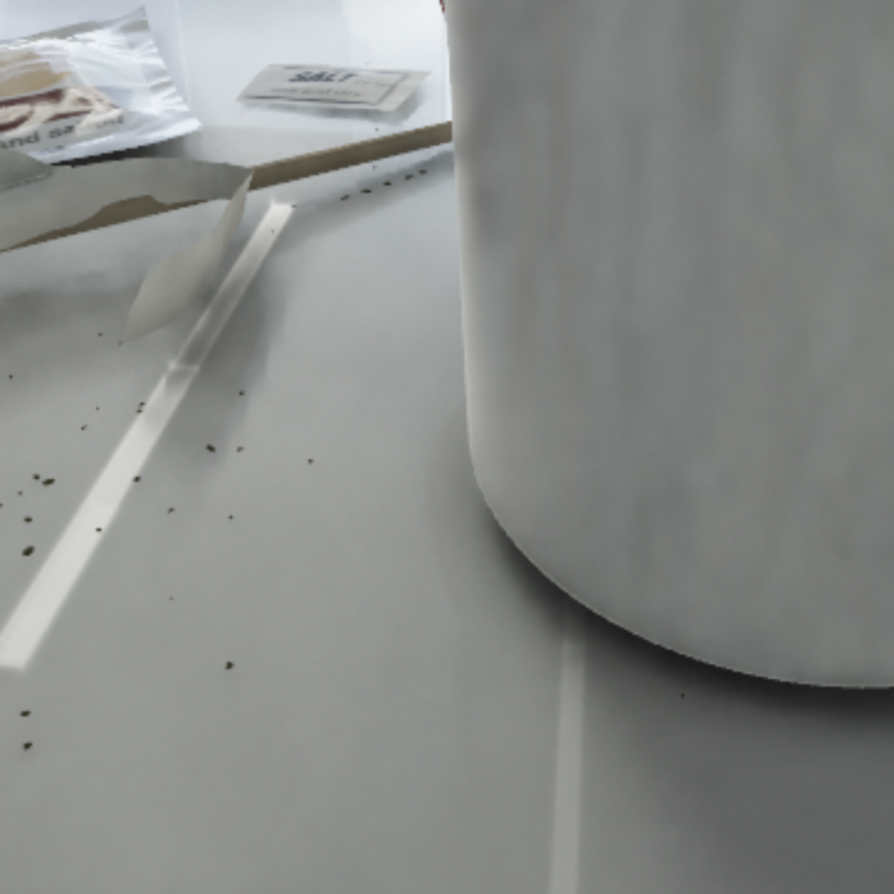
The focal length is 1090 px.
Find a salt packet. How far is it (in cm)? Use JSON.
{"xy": [366, 87], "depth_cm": 24.2}
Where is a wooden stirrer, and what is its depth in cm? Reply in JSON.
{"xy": [339, 154], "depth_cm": 20.0}
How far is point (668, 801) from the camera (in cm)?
9.4
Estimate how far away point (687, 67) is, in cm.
7.4
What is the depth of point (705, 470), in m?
0.091
